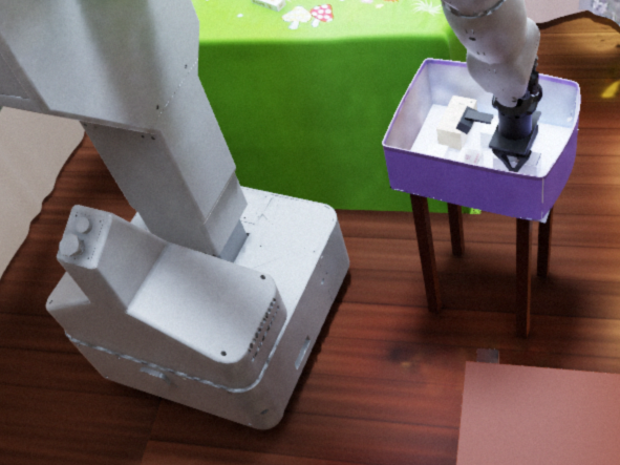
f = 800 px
Quick one: the spot at (366, 214) or the spot at (204, 400), which is farther out from the camera?
The spot at (366, 214), it's more distant.
Quick one: the stool at (432, 280) or the spot at (447, 9), which is farther out from the camera?
The stool at (432, 280), it's more distant.
Quick one: the spot at (165, 50) or the spot at (121, 211), which is farther out from the camera?
The spot at (121, 211), it's more distant.
What's the depth to the spot at (212, 265)?
Depth: 5.3 feet.
does the camera sit more than 4 feet from the spot at (217, 196)
Yes.
Give an estimate of the distance between the spot at (217, 196) and the stool at (432, 280).
They're about 1.7 feet apart.
